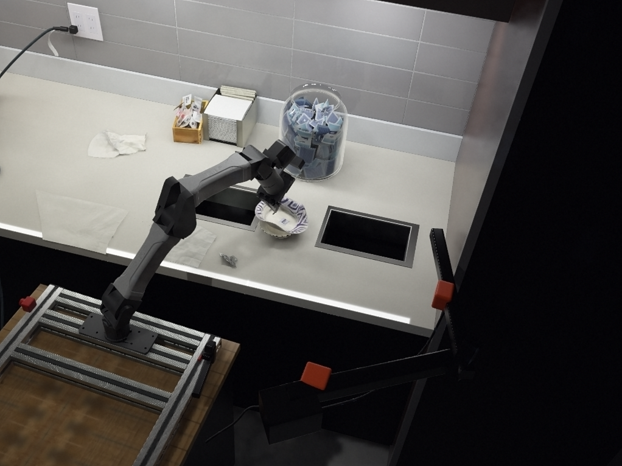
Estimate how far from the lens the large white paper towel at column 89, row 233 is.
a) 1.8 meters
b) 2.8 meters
a) 1.8 meters
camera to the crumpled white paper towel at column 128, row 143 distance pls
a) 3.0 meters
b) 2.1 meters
b) 2.1 meters
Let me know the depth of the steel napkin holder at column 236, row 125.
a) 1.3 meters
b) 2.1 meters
b) 2.1 meters
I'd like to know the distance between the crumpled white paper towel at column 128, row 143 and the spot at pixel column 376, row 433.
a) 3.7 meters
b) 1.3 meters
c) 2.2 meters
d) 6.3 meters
b) 1.3 meters
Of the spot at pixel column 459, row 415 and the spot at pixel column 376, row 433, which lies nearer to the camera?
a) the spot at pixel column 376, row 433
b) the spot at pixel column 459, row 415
b) the spot at pixel column 459, row 415
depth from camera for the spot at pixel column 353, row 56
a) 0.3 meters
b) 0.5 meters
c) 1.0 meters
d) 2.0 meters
d) 2.0 meters
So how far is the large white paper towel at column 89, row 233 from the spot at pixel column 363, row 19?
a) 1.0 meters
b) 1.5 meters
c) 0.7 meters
a) 1.0 meters
